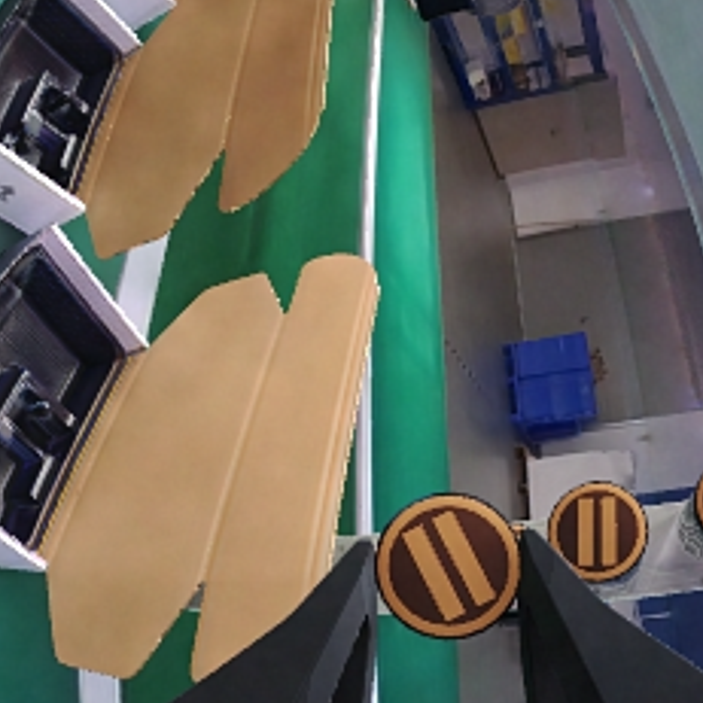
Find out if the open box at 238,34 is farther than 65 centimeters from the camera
no

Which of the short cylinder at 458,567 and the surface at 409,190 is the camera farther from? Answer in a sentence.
The surface at 409,190 lies farther out.

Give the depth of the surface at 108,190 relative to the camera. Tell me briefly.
Roughly 35.8 centimeters from the viewpoint.

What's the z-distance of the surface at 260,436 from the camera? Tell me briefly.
Close to 28.9 centimeters.

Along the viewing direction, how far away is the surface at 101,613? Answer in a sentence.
It's about 25.1 centimeters away.

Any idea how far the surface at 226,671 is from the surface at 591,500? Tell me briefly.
Approximately 12.0 centimeters.

